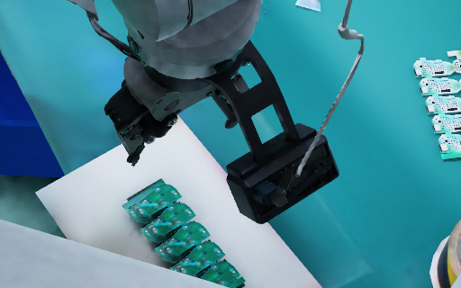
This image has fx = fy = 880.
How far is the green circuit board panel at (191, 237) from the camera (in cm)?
72.7
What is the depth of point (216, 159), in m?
0.75
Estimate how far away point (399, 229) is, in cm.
71.5
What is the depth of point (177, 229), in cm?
69.7
